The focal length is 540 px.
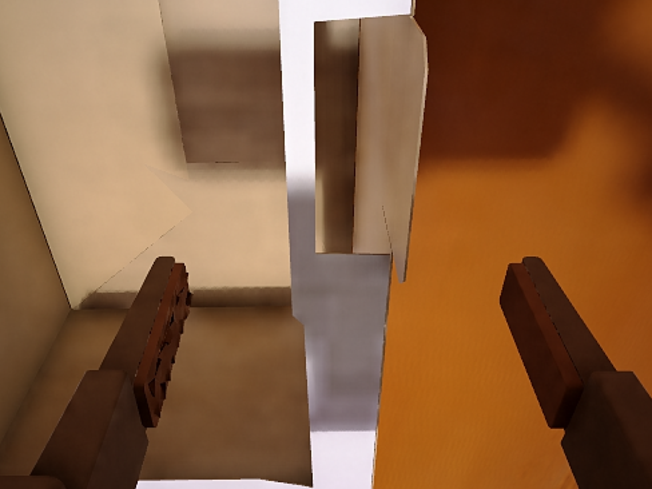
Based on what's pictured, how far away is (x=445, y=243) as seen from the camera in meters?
0.27

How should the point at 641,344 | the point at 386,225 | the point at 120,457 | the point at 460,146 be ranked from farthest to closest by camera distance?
the point at 641,344 → the point at 460,146 → the point at 386,225 → the point at 120,457

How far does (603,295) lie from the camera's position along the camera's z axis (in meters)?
0.29

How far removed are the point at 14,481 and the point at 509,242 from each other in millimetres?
240

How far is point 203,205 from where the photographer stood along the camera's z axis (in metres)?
0.24

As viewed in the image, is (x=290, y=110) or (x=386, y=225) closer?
(x=290, y=110)

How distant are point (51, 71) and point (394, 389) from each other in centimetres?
24.5

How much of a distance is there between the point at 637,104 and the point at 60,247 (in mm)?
262

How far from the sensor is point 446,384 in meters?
0.33

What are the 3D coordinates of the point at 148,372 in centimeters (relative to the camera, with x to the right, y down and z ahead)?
(-3.1, 2.3, 9.6)

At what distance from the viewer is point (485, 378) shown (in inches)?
12.87

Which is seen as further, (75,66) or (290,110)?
(75,66)

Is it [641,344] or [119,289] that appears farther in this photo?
[641,344]

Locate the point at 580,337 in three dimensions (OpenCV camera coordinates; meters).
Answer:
(0.048, 0.017, 0.103)

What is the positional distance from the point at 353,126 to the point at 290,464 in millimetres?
133

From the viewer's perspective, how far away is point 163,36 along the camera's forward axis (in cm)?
19.6

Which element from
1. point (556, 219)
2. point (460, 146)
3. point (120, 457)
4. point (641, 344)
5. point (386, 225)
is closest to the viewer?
point (120, 457)

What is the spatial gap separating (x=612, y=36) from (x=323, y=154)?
12.1 cm

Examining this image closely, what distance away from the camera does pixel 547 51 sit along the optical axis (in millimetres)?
212

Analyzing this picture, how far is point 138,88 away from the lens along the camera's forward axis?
207mm

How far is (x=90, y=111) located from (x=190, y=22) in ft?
0.18

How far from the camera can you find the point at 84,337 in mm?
257

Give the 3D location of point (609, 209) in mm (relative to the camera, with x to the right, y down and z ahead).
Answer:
(134, -17, 259)
